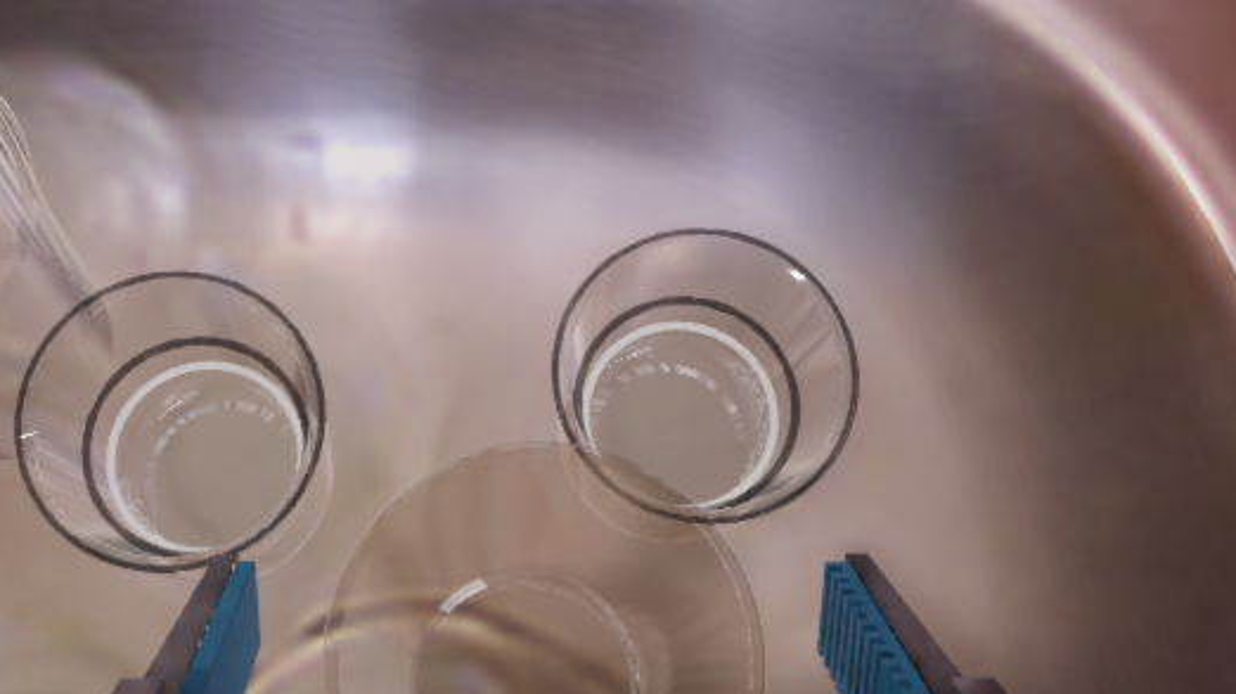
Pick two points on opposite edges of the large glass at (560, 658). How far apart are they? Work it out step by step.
Actual size ≈ 7.0 cm
Opposite edges: (322, 658), (766, 658)
Apparent size = 766 - 322 = 444 px
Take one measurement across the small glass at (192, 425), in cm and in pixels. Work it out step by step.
Actual size ≈ 5.7 cm
Opposite edges: (14, 439), (326, 415)
Apparent size = √((326 - 14)² + (439 - 415)²) = 313 px
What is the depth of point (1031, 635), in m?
0.288
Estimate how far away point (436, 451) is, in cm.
30.7
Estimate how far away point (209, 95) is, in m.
0.318
